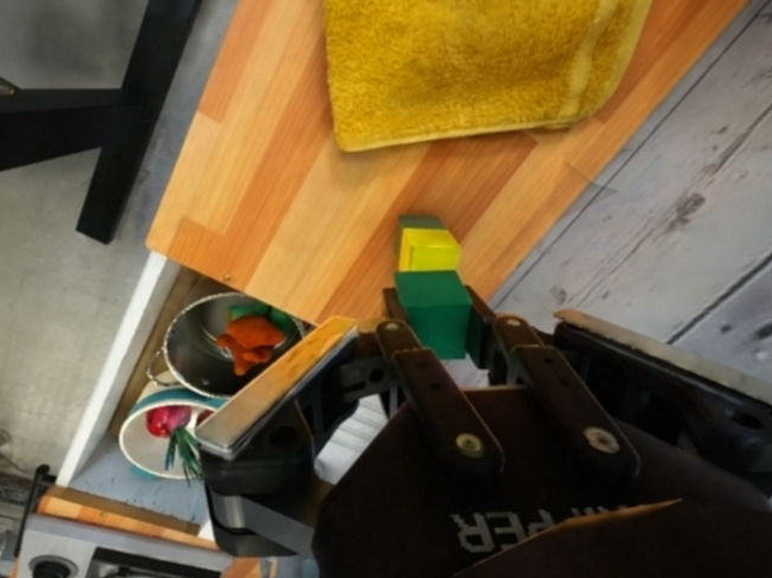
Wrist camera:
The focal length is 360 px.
axial distance tip to the green block at 417,220	9.0 centimeters
measured fingertip distance to the orange plush toy at 247,334	23.3 centimeters
the radish at 163,418 relative offset (hand frame)	left: 23.8 centimeters / down: 21.1 centimeters / forward: 17.5 centimeters
